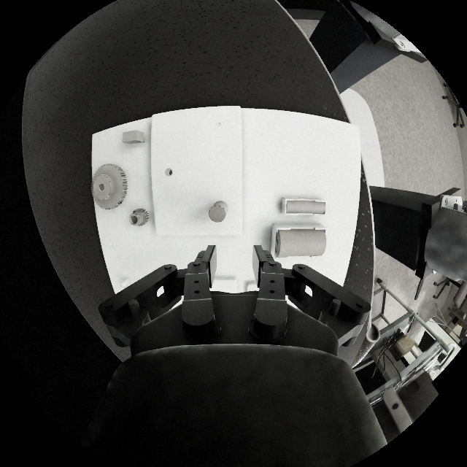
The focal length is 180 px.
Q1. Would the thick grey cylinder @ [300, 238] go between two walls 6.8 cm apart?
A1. Yes.

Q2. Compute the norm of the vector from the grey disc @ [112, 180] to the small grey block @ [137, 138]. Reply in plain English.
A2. roughly 6.5 cm

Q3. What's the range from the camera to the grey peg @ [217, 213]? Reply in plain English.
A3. About 16.4 cm from the camera.

